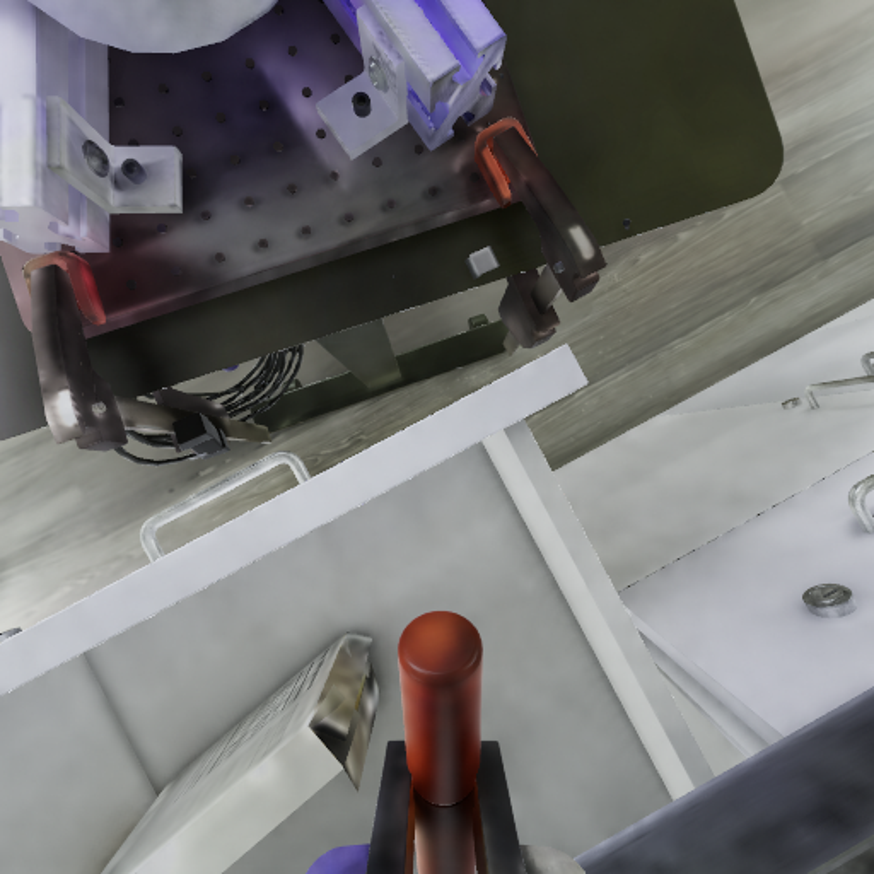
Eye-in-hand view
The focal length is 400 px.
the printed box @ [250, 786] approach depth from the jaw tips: 9.2 centimetres
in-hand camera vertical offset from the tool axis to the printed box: 7.8 centimetres down
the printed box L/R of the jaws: left
